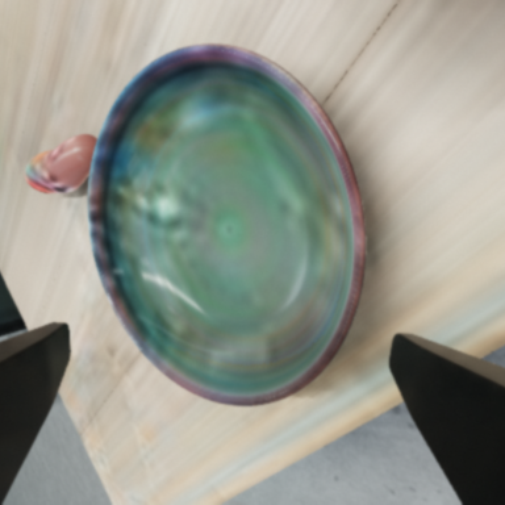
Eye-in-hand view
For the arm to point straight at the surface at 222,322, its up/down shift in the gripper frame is 3 in down.
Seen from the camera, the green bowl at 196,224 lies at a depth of 11 in.
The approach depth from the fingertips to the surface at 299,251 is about 5 in.
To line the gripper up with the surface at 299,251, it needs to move 2 in to the right.
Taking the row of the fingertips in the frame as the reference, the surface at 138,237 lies above it.
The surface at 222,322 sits 7 in from the gripper's fingertips.
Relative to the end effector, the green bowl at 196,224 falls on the left.
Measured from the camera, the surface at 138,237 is 12 in away.
